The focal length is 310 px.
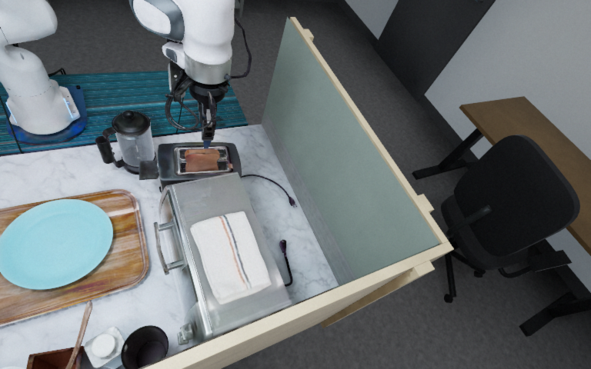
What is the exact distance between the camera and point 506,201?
1.452 m

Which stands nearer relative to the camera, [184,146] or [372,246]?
[372,246]

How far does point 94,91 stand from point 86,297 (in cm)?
79.2

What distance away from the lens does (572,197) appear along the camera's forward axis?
1.176 meters

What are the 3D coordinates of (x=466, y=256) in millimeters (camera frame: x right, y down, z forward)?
(966, 406, 1737)

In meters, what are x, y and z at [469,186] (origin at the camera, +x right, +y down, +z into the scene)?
(0.939, 0.010, 1.659)

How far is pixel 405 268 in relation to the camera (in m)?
0.547

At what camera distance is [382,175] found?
703mm

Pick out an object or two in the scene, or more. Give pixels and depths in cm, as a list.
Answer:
- silver toaster oven (173, 213): 74.9 cm
- toast (198, 157): 82.0 cm
- coffee press (138, 153): 94.2 cm
- white striped towel (224, 234): 74.5 cm
- light teal plate (50, 246): 81.4 cm

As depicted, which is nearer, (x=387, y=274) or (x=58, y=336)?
(x=387, y=274)

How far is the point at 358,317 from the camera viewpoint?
1829mm

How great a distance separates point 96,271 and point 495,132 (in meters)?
2.234

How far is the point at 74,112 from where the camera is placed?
1057 mm

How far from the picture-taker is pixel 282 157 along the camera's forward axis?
46.32 inches

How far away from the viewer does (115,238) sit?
871mm

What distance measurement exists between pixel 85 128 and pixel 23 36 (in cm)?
35.7

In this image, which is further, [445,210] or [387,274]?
[445,210]

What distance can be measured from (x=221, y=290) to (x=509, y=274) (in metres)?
1.722
